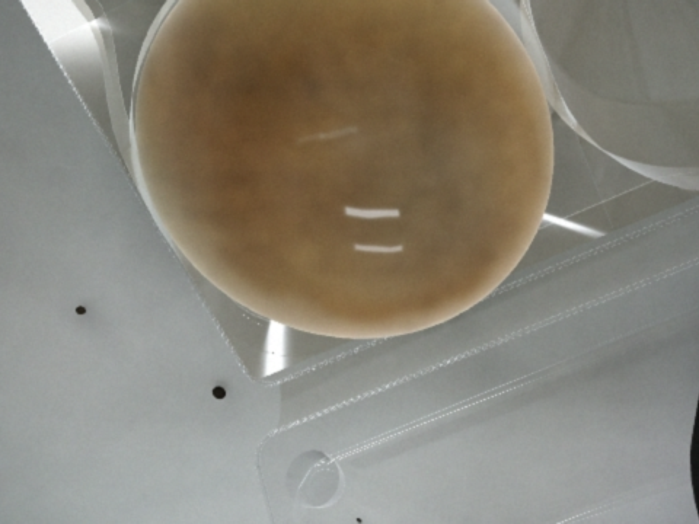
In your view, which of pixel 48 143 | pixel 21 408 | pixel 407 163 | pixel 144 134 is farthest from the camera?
pixel 21 408

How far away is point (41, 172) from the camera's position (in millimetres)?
161

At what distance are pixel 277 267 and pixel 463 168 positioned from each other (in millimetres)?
20

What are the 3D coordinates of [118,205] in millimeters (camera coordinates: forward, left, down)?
(163, 37, -9)

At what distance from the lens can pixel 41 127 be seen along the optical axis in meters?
0.157

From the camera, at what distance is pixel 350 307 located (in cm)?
9.8

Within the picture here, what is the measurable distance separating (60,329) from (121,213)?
2.5cm

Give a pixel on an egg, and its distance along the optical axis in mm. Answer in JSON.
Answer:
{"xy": [238, 127], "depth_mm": 95}

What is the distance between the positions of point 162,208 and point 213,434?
8.1cm

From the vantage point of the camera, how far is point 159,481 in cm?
18.7

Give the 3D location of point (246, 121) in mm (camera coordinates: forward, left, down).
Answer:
(95, 10, -13)

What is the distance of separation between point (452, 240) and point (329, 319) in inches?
0.66

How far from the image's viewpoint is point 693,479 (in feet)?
0.245

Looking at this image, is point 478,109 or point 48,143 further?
point 48,143

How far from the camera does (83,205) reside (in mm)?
163

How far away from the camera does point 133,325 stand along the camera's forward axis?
0.567 ft

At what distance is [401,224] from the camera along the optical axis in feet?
0.297

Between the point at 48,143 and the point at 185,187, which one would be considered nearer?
the point at 185,187
